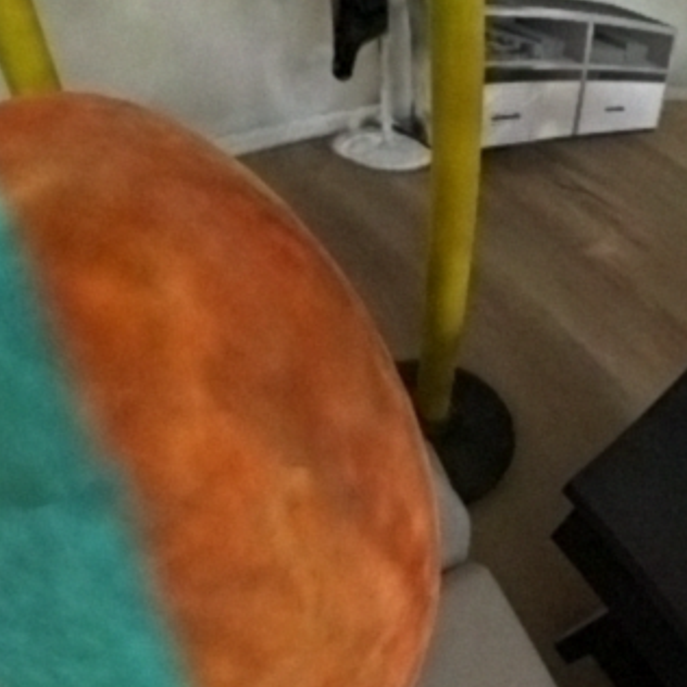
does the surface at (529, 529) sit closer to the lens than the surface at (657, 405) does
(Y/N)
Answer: N
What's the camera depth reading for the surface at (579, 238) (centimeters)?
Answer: 150.2 cm
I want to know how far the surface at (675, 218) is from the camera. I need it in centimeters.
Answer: 164.8 cm
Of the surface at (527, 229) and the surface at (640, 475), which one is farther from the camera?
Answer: The surface at (527, 229)
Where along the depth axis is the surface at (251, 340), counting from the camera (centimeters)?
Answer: 7.6 cm
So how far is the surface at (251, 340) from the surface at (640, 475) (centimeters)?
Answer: 53.7 cm
